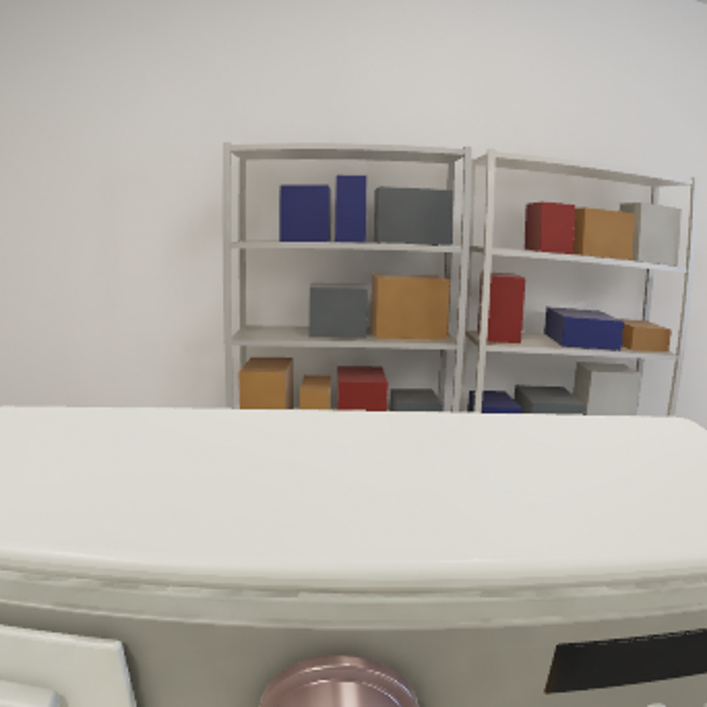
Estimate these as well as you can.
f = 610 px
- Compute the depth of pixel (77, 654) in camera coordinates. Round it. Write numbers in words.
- fifteen centimetres
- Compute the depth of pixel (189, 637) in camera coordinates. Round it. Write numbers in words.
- sixteen centimetres
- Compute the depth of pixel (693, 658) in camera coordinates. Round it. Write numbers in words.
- sixteen centimetres
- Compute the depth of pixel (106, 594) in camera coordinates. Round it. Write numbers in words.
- sixteen centimetres
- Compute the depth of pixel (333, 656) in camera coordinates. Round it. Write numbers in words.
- sixteen centimetres
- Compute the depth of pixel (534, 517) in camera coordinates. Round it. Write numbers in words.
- eighteen centimetres
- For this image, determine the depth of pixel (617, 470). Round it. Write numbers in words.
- twenty-two centimetres
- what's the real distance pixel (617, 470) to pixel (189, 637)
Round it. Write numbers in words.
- seventeen centimetres
